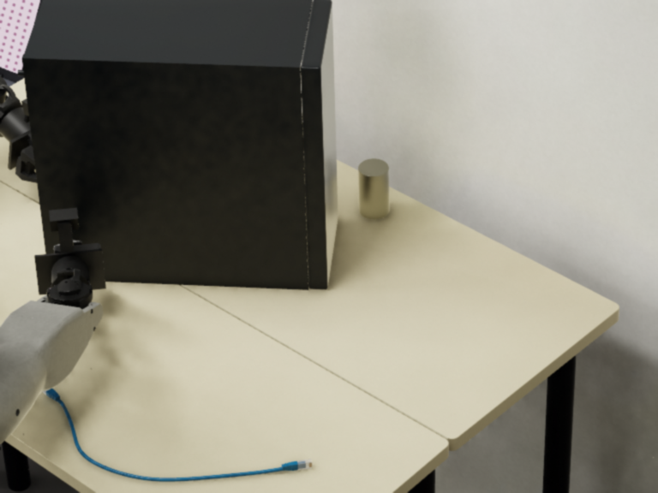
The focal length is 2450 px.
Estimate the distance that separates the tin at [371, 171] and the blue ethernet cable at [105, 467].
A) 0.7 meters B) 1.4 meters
A
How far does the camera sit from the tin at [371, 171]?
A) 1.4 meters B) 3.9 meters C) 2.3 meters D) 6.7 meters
B
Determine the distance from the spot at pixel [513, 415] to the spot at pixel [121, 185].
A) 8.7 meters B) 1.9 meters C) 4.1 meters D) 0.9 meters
D
